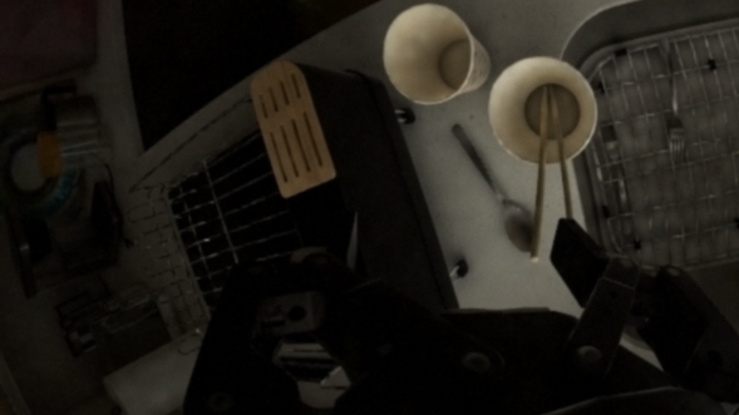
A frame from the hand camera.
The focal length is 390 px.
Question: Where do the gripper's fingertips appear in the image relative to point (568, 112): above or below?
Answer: below

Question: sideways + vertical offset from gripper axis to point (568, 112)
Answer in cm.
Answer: right by 15.7, up by 1.8

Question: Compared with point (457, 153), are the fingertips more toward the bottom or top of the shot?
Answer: bottom

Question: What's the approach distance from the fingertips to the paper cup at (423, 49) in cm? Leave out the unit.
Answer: 26.4

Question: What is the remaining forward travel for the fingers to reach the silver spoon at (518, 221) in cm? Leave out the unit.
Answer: 22.6

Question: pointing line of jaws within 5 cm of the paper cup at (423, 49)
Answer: no

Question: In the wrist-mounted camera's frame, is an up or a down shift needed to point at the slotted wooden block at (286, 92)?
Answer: up

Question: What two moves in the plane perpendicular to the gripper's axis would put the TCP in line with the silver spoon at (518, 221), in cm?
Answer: right by 11.7, down by 10.8

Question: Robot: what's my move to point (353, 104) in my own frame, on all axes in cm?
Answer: left by 5.9, up by 2.4, forward by 19.6

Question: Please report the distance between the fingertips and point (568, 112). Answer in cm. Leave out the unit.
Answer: 26.8

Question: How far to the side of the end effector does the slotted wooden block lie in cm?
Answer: left by 11.0

